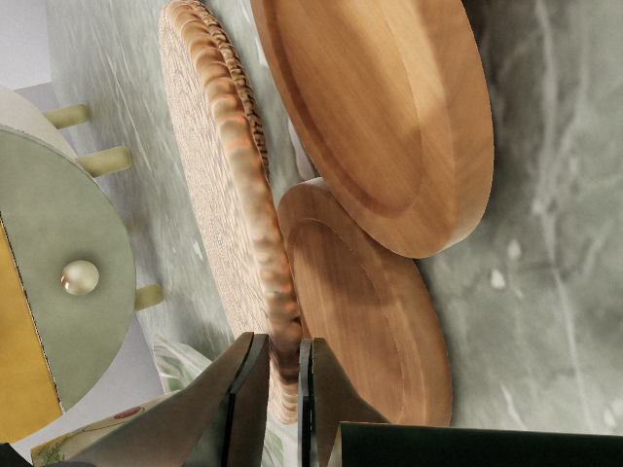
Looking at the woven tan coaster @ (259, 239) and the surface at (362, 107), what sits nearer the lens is the woven tan coaster @ (259, 239).
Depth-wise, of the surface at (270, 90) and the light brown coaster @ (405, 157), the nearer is the light brown coaster @ (405, 157).
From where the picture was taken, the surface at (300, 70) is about 7.2 inches away.
